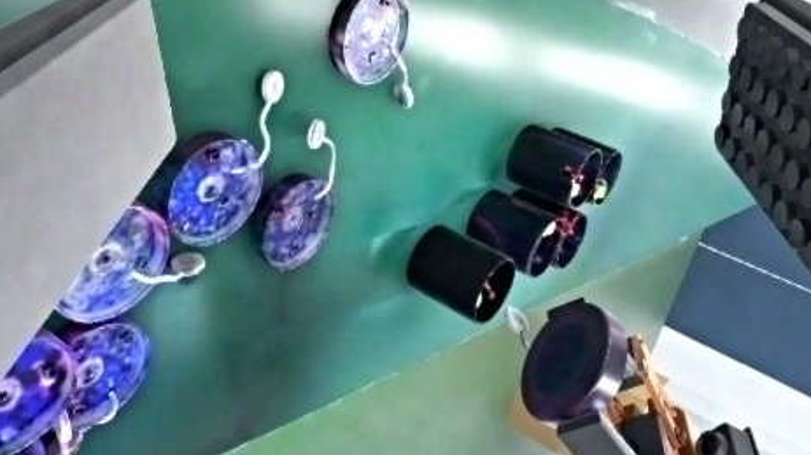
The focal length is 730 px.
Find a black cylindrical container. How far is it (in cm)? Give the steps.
Position in the image: (442, 254)
Edges: (413, 250), (506, 297)
Apparent size = √((506 - 413)² + (297 - 250)²) = 104 px
Real size ≈ 9.3 cm
Distance from the camera = focal length × real size / apparent size = 730 × 9.3 / 104 = 65.3 cm
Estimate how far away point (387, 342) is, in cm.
63.6
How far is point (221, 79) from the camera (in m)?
0.368
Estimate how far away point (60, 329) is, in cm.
34.5
